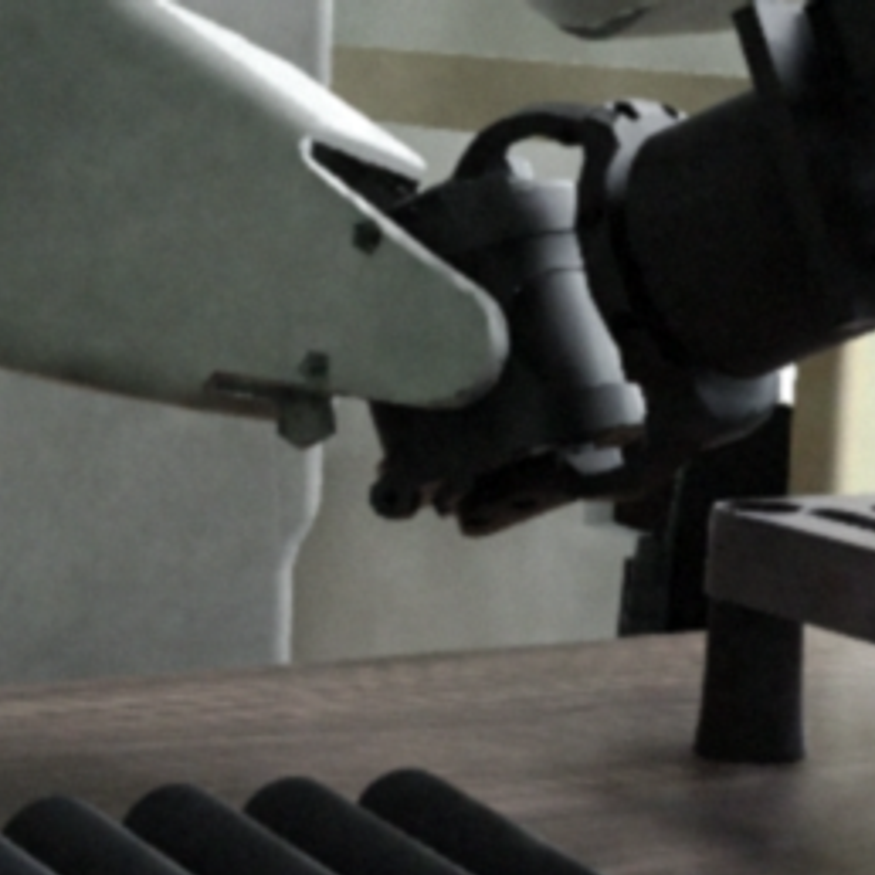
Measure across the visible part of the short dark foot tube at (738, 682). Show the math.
True size ≈ 2.4 cm
Opposite edges: (702, 678), (803, 690)
Apparent size = sqrt((803 - 702)^2 + (690 - 678)^2) = 102 px
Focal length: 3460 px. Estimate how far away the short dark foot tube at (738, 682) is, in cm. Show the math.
Depth = focal length * true size / apparent size = 3460 * 2.4 / 102 = 81.4 cm
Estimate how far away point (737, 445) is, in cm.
199.5
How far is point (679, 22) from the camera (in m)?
1.199
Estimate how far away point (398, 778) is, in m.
0.696
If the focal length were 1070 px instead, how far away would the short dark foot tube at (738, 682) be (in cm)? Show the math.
Depth = focal length * true size / apparent size = 1070 * 2.4 / 102 = 25.2 cm
